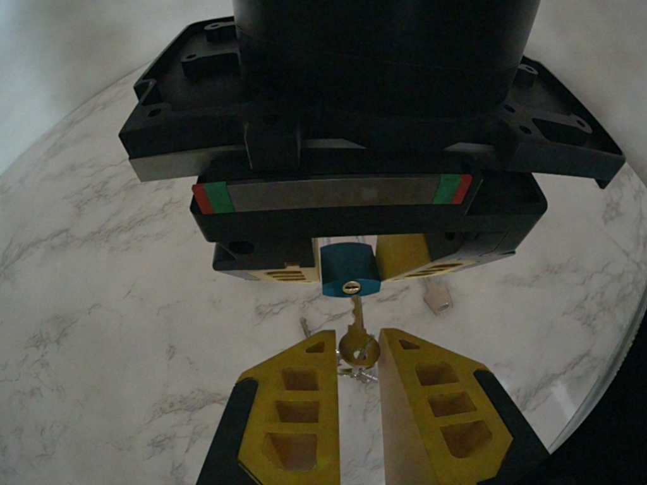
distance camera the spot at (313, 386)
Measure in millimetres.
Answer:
The camera is 85 mm from the spot at (313, 386).
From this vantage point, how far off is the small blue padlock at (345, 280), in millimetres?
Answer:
Roughly 124 mm.
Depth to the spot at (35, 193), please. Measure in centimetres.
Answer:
Around 29.1 cm.
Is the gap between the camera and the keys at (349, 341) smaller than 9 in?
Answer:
Yes.
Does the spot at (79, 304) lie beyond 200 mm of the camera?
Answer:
Yes.
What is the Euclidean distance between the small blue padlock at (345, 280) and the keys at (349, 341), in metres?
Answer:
0.032 m or so.
